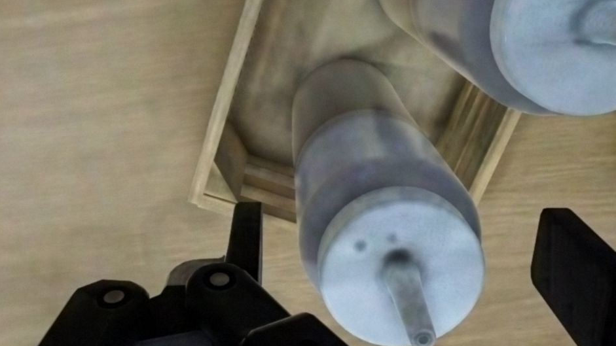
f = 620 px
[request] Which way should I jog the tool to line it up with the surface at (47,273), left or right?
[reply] Left
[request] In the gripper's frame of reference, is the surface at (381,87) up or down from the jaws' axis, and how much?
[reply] Up 18 millimetres
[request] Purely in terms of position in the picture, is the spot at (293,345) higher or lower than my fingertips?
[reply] Lower
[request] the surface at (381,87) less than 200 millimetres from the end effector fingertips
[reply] Yes
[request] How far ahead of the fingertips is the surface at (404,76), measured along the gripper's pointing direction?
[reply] 130 millimetres
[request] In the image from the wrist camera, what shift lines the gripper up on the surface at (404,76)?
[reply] Right 25 millimetres, up 13 millimetres
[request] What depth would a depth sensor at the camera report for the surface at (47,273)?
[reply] 327 millimetres
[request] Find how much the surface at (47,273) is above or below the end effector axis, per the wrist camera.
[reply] Down 92 millimetres
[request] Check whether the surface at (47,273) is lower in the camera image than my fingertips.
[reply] Yes
